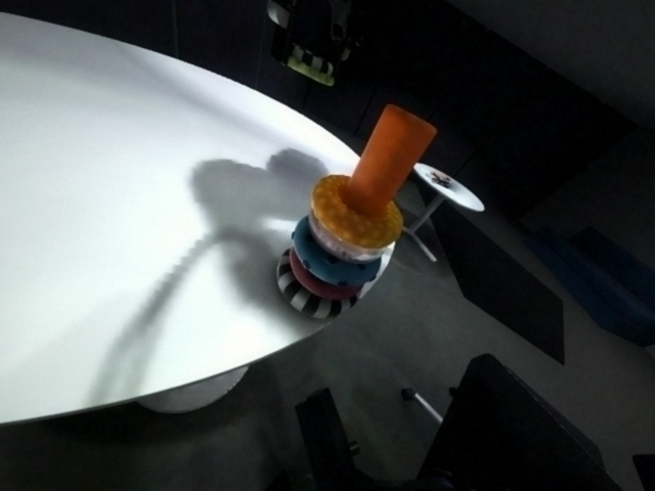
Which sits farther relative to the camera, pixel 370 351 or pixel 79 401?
pixel 370 351

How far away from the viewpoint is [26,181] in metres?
0.20

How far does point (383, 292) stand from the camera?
1.75m

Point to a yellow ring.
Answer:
(341, 228)

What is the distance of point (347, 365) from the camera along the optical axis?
3.990 feet

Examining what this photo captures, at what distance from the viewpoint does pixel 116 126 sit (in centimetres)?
31.2

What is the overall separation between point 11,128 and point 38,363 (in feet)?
0.98

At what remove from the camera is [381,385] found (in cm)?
121.4

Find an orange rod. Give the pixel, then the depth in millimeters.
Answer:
[390, 159], 142 millimeters

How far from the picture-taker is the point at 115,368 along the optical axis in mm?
140

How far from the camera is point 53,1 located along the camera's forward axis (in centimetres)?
77.6

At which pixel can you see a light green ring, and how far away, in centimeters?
[323,78], 21.6 centimeters

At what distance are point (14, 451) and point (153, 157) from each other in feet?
3.63

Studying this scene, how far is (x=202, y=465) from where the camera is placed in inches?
30.09

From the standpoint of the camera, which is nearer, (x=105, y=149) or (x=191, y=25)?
(x=105, y=149)

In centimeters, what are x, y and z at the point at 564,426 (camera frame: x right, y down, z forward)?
(98.6, 75.2, 86.5)

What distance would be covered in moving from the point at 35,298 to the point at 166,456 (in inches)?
39.71

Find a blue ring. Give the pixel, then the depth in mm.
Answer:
[340, 270], 179 mm

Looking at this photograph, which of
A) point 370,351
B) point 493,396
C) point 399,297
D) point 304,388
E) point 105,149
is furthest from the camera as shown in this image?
point 399,297

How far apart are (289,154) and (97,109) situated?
30.9 centimetres

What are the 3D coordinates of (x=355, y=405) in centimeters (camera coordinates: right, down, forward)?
(14.8, 84.1, 109.1)
